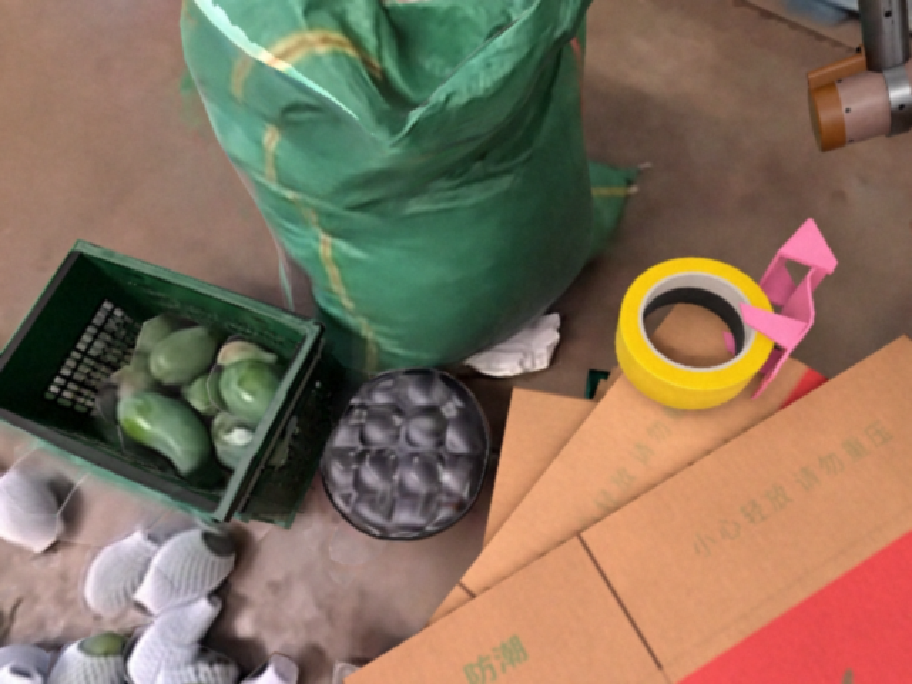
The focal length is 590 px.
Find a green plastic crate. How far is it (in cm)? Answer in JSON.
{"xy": [63, 329], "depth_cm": 115.0}
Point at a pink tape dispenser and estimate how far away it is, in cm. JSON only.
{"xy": [795, 317], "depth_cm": 44.6}
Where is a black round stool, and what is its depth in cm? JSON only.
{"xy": [419, 423], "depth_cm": 104.6}
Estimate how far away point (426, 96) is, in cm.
62.4
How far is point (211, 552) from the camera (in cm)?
108.1
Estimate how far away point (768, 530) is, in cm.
41.4
